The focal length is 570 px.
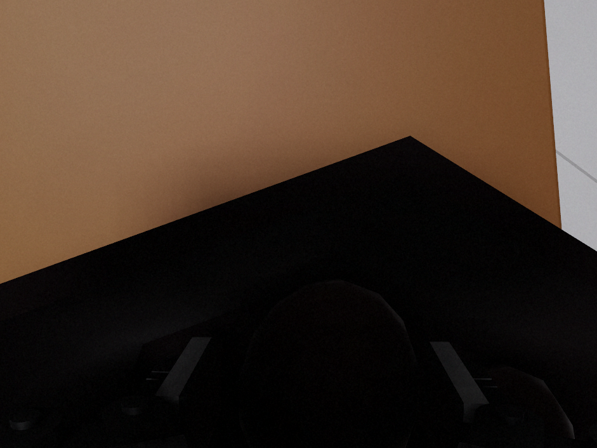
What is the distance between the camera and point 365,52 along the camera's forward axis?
162 millimetres

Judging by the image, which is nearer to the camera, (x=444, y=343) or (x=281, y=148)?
(x=444, y=343)

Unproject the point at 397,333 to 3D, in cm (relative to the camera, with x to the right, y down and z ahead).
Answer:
(2.4, 2.7, 13.9)

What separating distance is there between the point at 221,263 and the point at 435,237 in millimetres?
44

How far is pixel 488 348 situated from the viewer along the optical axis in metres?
0.166

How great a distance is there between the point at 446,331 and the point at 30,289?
0.385 ft

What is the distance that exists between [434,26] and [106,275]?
0.387ft

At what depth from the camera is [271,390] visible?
133 mm

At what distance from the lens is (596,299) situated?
111 mm

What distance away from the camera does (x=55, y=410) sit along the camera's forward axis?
106mm

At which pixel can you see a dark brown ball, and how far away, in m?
[302,386], 0.129 m

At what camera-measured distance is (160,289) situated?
0.113m

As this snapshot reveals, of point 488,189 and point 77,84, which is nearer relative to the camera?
point 488,189

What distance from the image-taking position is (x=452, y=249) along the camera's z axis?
0.118 meters

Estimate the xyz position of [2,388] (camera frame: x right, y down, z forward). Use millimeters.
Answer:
(-60, 33, 115)

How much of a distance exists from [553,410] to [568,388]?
1.9 cm

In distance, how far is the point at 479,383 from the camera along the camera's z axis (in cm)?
13.0

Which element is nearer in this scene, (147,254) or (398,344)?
(147,254)
